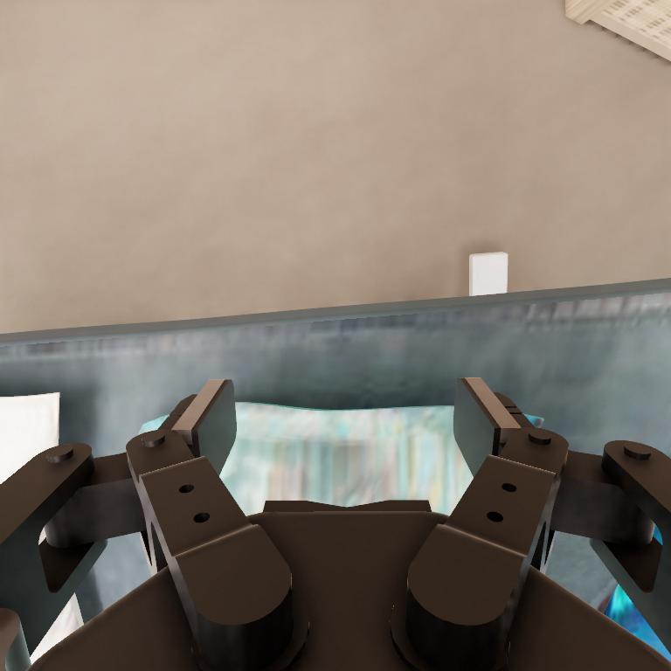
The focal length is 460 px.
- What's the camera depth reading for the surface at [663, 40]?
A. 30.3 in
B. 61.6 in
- A
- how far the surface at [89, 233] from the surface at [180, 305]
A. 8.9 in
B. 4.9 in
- A
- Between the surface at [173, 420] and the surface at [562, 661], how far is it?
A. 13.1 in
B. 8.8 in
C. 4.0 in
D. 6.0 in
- C
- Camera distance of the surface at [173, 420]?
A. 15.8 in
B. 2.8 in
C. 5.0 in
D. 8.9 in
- C
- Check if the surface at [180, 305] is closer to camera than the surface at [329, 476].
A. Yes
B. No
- B
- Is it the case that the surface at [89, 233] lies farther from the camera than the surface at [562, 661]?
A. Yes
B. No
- A
